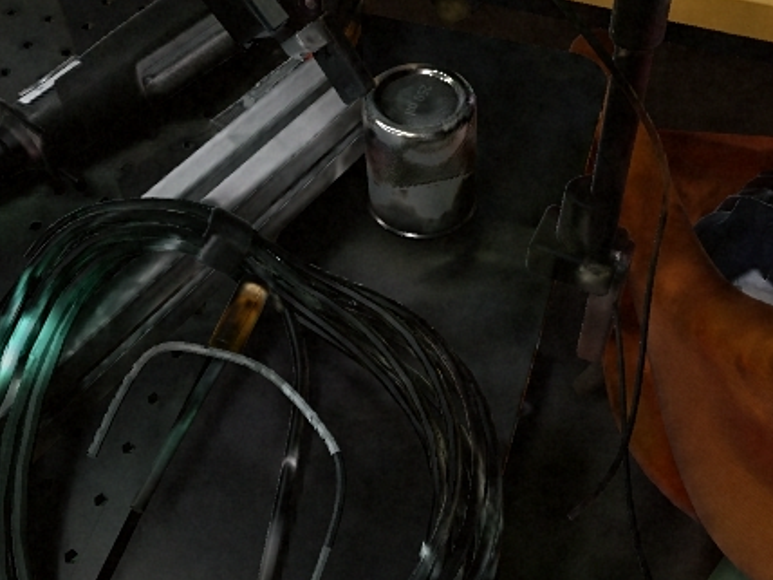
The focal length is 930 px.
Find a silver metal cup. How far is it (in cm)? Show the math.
Location: (427, 161)
Endpoints: (418, 63), (422, 240)
Size in the image = √((422 − 418)² + (240 − 63)²) = 177 px
Physical size ≈ 8.6 cm
Distance from the camera = focal length × physical size ÷ size in the image = 930 × 8.6 ÷ 177 = 45.2 cm
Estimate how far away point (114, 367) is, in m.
0.400
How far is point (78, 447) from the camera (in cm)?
39.2
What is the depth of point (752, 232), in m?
0.724
